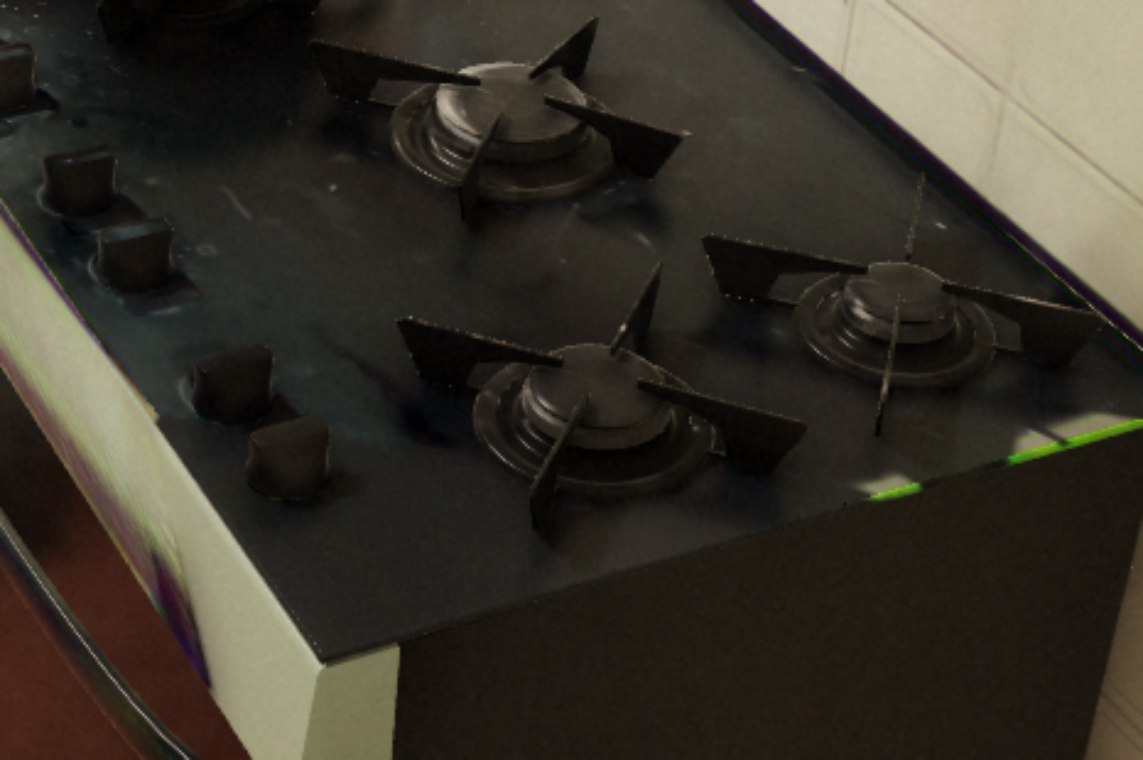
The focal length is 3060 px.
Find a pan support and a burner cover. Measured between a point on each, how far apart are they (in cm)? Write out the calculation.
Pan support: at (1043, 324), depth ≈ 165.4 cm
Burner cover: at (903, 275), depth ≈ 167.6 cm
Gap in the image plane ≈ 7.7 cm
Depth gap = 167.6 - 165.4 = 2.2 cm
Straight-line distance = sqrt(gap in the image plane^2 + depth gap^2) = sqrt(7.7^2 + 2.2^2) = 8.0 cm
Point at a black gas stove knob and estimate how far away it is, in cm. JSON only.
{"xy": [91, 194], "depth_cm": 171.3}
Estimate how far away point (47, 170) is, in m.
1.709
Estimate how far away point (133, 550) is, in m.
1.602
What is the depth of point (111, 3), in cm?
186.3
